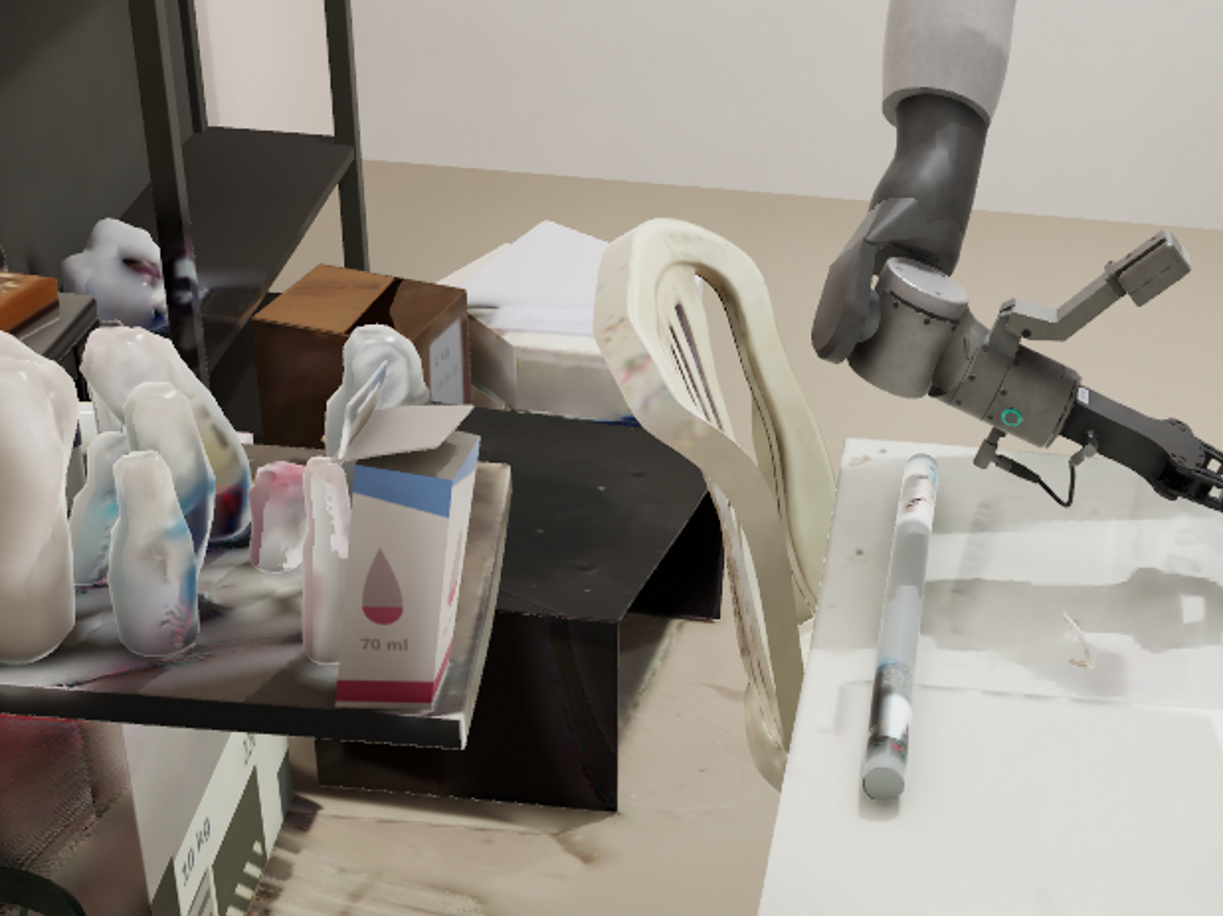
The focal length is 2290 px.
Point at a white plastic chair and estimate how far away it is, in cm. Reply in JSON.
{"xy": [796, 501], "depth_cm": 209.9}
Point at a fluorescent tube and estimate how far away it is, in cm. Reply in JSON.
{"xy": [895, 673], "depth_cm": 141.3}
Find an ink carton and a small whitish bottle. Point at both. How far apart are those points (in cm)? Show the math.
Ink carton: pixel (422, 531), depth: about 113.1 cm
Small whitish bottle: pixel (165, 556), depth: about 117.1 cm
Offset across the image: about 14.1 cm
Depth offset = 117.1 - 113.1 = 4.0 cm
Straight-line distance = sqrt(offset across the image^2 + depth offset^2) = sqrt(14.1^2 + 4.0^2) = 14.7 cm
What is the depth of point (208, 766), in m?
2.189
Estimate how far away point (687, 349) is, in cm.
190.7
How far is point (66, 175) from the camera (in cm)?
280.5
